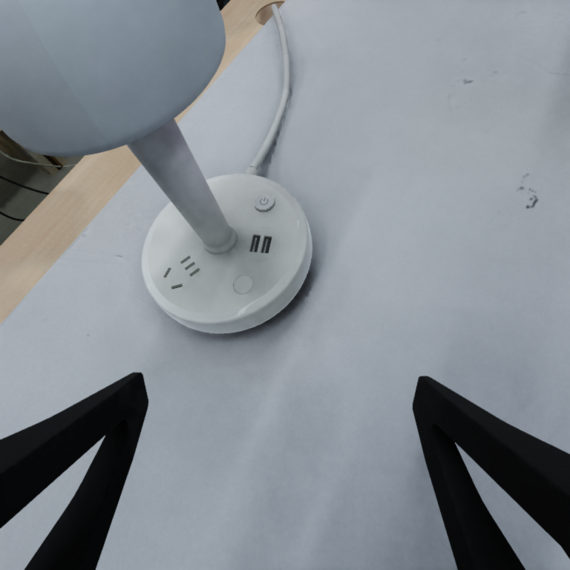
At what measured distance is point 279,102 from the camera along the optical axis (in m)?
0.326

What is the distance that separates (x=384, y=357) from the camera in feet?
0.698

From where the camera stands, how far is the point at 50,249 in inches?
12.94

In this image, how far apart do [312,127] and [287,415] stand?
240 millimetres

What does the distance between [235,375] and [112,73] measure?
0.577ft

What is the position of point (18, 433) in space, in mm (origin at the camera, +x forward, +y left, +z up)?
(72, 56, -31)

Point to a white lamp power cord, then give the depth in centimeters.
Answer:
(278, 117), 30.8 centimeters

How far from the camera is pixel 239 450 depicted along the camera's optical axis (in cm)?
20.5

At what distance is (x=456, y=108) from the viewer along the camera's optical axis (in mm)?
285

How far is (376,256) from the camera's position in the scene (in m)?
0.242

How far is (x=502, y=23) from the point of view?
1.040 ft

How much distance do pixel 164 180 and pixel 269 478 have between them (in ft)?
0.558

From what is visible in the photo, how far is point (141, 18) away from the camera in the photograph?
9.1 cm

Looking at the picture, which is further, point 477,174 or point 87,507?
point 477,174

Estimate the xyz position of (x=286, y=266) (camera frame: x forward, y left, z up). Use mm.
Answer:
(216, -1, 12)

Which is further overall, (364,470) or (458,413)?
(364,470)

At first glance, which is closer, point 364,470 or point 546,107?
point 364,470

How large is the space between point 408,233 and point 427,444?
6.69 inches
